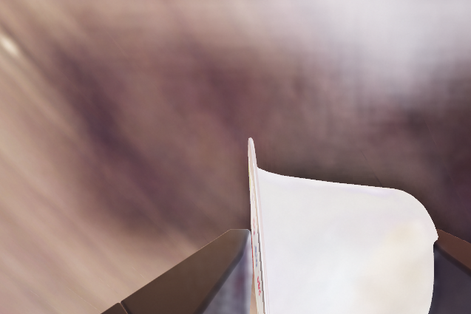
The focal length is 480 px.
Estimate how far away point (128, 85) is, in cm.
10.6
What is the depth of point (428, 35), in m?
0.084
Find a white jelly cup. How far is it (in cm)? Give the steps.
Location: (339, 280)
Edge pixels: (253, 274), (434, 267)
Apparent size = √((434 − 253)² + (274 − 267)²) = 181 px
Real size ≈ 3.0 cm
Distance from the camera = focal length × real size / apparent size = 480 × 3.0 / 181 = 8.0 cm
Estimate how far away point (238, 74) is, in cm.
9.8
